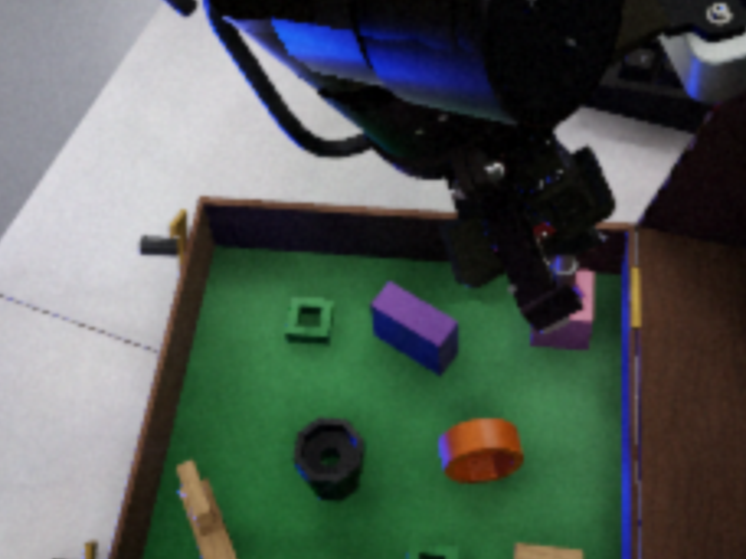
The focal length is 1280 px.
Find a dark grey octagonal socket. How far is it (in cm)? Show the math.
Location: (312, 436)
Endpoints: (330, 419), (330, 499)
Size in the image = 499 - 419 = 80 px
Physical size ~ 3.3 cm
Distance = focal length * physical size / size in the image = 1280 * 3.3 / 80 = 52.8 cm
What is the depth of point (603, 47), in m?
0.344
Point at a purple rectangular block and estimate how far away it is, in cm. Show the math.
Location: (430, 325)
Endpoints: (373, 302), (457, 354)
Size in the image = sqrt((457 - 373)**2 + (354 - 302)**2) = 99 px
Physical size ~ 4.4 cm
Distance = focal length * physical size / size in the image = 1280 * 4.4 / 99 = 56.9 cm
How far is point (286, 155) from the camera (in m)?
0.668
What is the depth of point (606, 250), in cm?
57.8
